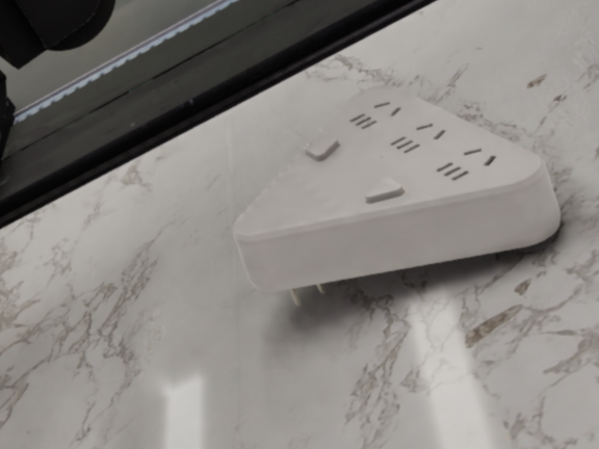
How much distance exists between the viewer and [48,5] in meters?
0.591

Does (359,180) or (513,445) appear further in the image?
(359,180)

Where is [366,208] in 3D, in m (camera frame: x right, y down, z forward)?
(0.028, -0.007, 0.535)

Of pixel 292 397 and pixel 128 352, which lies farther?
pixel 128 352

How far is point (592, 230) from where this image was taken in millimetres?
522

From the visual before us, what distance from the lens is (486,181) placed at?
1.715 ft

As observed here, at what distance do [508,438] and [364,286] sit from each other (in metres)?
0.132

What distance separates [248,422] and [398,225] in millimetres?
104

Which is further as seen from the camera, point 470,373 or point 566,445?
point 470,373

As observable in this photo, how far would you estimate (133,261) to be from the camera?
0.697 meters

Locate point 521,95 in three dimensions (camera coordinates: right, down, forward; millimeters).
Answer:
(107, -62, 628)

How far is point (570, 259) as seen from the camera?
515 millimetres

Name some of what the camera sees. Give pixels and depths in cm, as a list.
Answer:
- white power strip (400,201): 53.1 cm

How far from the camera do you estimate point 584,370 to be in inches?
18.25

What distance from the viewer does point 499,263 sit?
535 millimetres

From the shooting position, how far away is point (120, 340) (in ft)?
2.100

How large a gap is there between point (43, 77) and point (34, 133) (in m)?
0.096

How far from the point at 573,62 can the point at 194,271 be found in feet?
0.699
